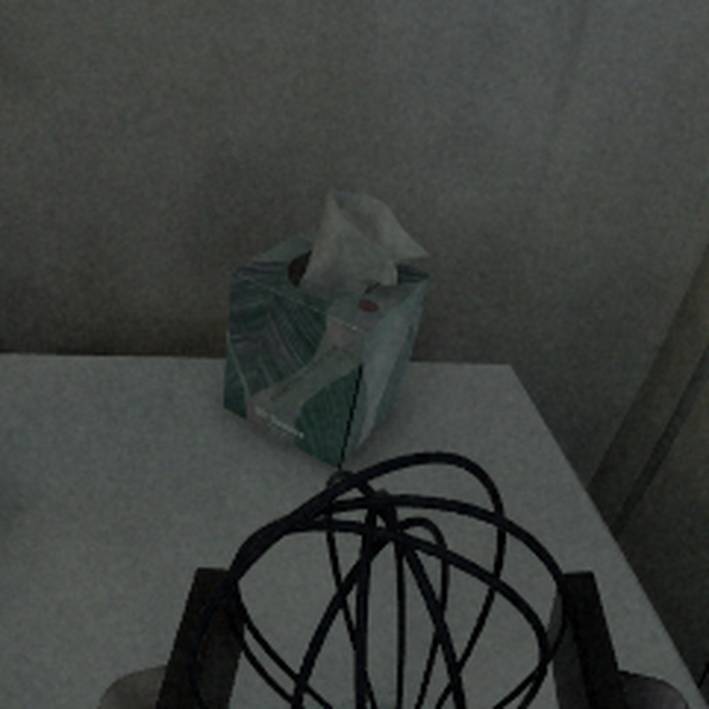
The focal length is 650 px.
greater camera distance (the spot at pixel (127,383), the tissue at (354,254)): spot at pixel (127,383)
farther object (the spot at pixel (263,113) | the spot at pixel (151,522)): spot at pixel (263,113)
the spot at pixel (330,275) vs the spot at pixel (272,175) farther: spot at pixel (272,175)
depth reading for the spot at pixel (339,357) (cm): 45
range to the spot at pixel (522,169) (cm): 76
